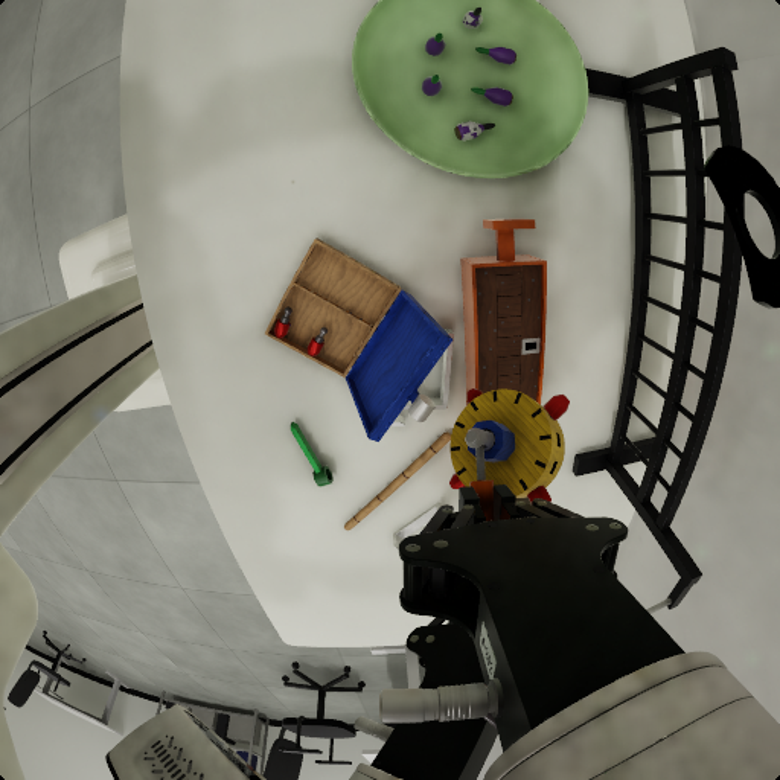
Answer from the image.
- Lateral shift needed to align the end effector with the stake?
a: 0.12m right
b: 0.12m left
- b
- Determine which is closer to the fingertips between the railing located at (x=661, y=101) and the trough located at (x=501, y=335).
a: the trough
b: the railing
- a
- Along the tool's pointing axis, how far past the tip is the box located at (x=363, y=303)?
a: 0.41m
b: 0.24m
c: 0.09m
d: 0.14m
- d
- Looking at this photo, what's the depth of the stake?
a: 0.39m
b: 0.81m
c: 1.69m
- a
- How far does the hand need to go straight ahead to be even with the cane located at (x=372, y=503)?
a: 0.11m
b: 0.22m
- b
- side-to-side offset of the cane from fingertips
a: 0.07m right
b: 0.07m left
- b
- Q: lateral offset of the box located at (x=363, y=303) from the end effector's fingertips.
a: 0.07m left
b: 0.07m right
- a
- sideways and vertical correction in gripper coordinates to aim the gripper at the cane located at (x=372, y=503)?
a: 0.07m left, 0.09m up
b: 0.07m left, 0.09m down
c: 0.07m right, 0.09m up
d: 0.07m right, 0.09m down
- b
